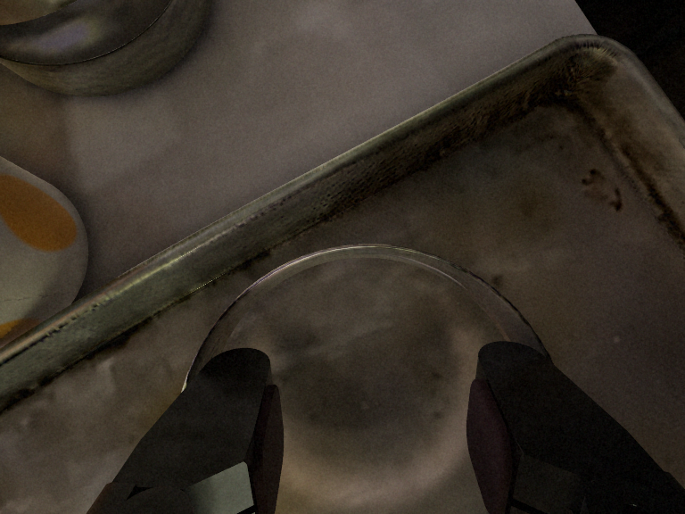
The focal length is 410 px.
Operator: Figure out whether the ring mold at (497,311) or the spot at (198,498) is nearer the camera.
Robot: spot at (198,498)
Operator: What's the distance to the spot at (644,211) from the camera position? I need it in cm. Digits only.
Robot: 18.8
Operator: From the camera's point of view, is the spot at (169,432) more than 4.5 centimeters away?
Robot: yes
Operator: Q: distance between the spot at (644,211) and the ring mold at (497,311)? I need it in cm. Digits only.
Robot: 10.2
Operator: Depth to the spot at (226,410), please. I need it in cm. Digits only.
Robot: 11.0
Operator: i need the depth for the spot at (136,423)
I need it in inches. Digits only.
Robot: 7.2
